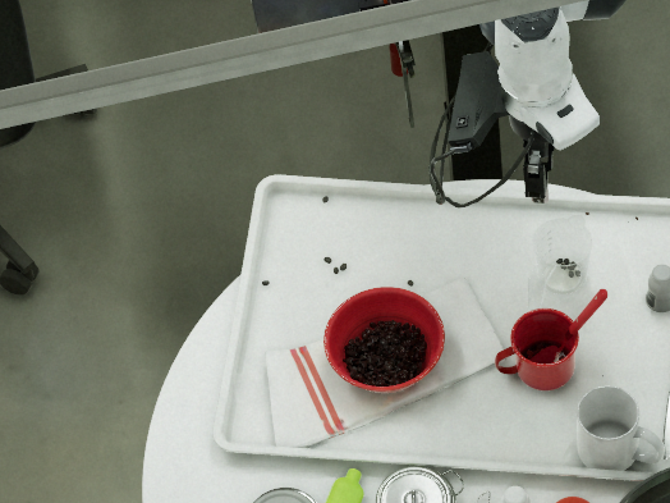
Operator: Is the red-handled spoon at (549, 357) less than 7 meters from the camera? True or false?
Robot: true
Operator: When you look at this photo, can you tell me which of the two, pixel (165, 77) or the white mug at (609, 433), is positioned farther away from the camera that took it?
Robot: the white mug at (609, 433)
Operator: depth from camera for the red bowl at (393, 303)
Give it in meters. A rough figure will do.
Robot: 3.3 meters
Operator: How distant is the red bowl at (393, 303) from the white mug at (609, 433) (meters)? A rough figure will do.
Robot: 0.3 meters
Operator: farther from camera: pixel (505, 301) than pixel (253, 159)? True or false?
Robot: false
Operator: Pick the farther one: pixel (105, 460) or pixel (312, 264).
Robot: pixel (105, 460)
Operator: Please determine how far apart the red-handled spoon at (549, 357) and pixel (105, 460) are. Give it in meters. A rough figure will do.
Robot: 1.1 meters
